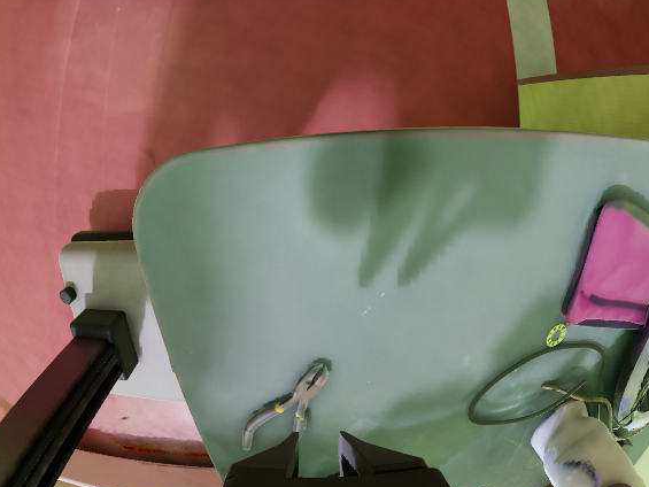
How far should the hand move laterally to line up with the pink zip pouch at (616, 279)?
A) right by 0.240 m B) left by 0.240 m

A) right by 0.240 m

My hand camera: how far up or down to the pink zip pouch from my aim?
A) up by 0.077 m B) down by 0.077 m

A) up by 0.077 m

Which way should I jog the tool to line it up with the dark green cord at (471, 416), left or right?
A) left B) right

B) right

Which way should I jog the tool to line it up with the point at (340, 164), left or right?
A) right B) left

A) right

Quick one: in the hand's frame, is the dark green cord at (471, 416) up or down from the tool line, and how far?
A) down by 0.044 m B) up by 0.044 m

A) down by 0.044 m

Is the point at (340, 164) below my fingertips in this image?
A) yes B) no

B) no

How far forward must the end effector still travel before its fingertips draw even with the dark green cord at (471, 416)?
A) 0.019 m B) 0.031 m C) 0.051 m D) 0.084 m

D) 0.084 m

